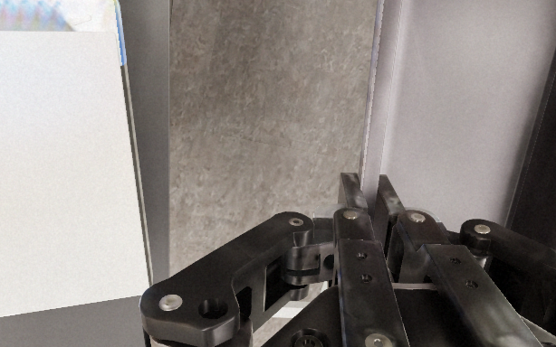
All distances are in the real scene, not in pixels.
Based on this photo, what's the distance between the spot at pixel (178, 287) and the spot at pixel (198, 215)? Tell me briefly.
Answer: It comes to 1318 mm.
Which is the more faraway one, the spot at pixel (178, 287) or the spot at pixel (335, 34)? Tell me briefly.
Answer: Farther: the spot at pixel (335, 34)
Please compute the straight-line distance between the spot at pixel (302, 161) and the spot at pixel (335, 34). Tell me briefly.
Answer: Looks like 451 mm.
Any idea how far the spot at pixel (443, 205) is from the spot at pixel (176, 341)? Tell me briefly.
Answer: Estimated: 156 mm.
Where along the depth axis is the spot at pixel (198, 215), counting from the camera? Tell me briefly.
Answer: Approximately 1377 mm.
